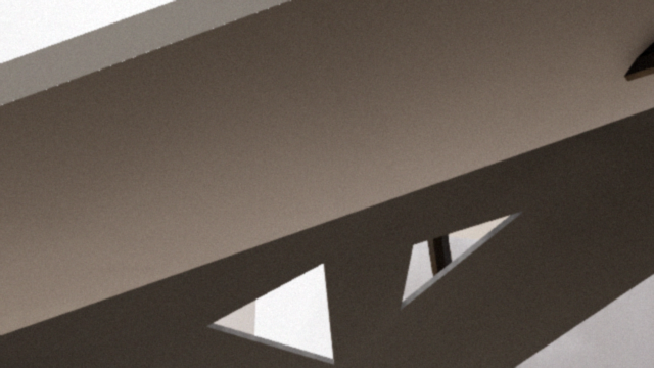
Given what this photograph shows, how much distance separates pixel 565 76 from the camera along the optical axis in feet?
0.486

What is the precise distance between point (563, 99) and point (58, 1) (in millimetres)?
1678

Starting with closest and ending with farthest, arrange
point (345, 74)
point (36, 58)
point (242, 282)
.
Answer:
point (36, 58), point (345, 74), point (242, 282)

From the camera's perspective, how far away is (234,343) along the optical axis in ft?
0.684

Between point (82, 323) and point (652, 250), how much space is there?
109mm

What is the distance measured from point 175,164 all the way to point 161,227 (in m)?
0.020

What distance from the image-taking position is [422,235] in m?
0.206

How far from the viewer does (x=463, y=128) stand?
15.2 cm

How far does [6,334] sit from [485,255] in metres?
0.091

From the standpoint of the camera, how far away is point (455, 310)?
8.27 inches

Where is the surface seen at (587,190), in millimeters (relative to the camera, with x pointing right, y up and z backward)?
(49, -1, -206)

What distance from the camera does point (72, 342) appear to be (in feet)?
0.676

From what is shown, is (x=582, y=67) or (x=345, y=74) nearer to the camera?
(x=345, y=74)

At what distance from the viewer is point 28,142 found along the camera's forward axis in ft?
0.364

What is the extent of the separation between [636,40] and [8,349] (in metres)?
0.128

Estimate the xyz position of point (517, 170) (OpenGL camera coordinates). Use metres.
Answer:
(0.036, 0.003, -0.205)

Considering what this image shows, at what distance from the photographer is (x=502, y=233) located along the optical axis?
0.680ft

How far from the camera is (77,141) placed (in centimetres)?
11.4

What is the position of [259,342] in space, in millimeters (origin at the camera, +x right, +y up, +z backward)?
(-13, -30, -209)

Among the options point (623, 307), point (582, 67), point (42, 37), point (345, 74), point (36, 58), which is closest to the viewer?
point (36, 58)

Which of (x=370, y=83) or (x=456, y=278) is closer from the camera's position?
(x=370, y=83)

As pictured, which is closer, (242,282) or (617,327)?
(242,282)

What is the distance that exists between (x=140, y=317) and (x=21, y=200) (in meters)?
0.087
